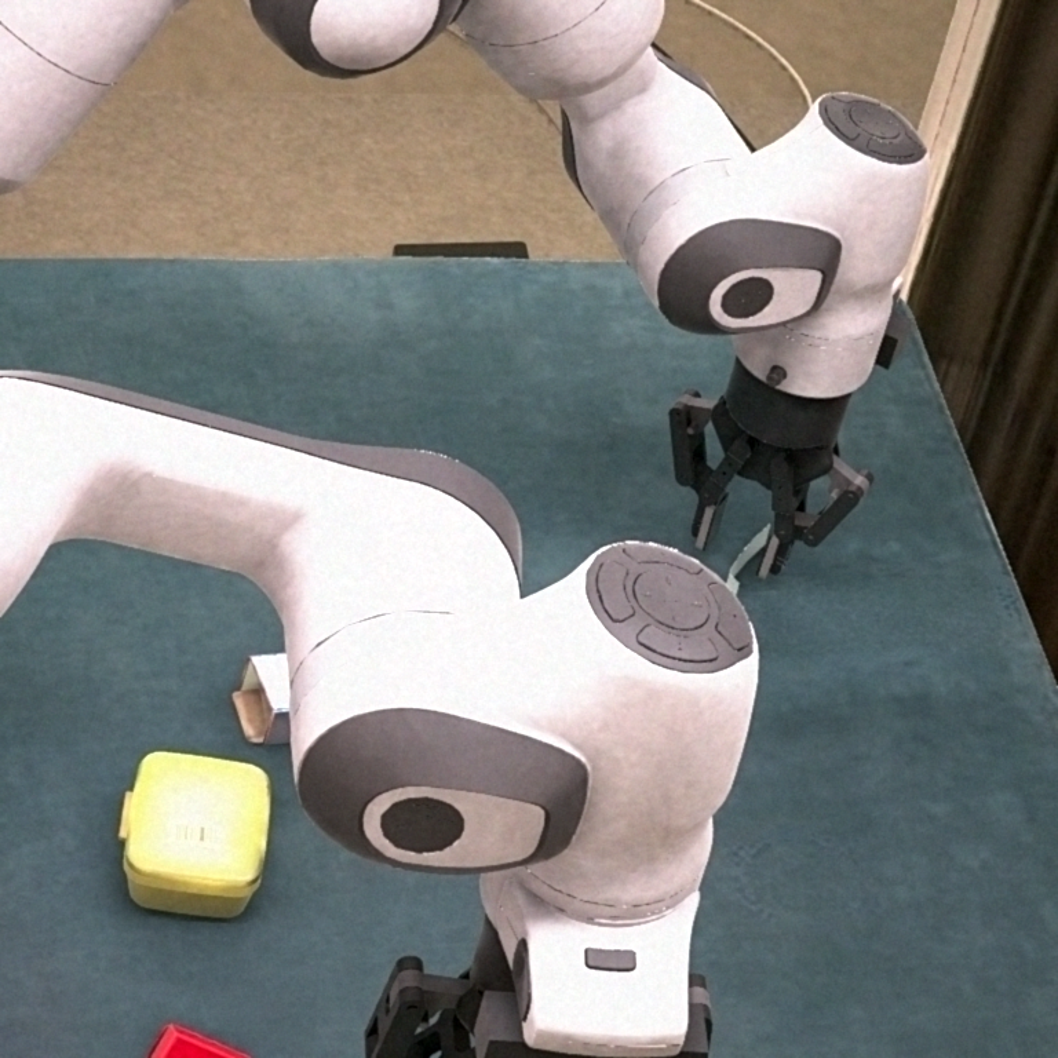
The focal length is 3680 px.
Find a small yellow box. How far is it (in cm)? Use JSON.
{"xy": [188, 816], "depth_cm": 208.1}
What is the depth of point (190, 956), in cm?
206.6
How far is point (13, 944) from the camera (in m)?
2.051
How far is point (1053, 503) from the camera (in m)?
3.128
